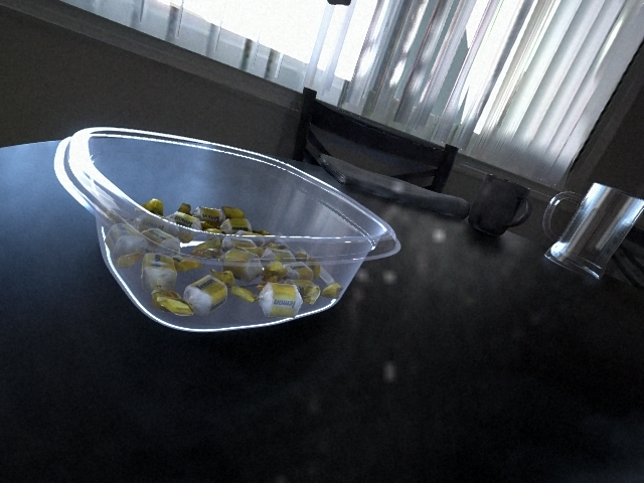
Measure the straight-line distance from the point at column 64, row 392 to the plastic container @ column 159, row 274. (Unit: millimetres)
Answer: Around 49 mm, point to point.
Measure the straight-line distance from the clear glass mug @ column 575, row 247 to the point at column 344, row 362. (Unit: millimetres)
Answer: Around 650 mm, point to point.
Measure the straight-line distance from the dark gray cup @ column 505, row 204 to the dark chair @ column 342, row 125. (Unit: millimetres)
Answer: Around 420 mm, point to point.
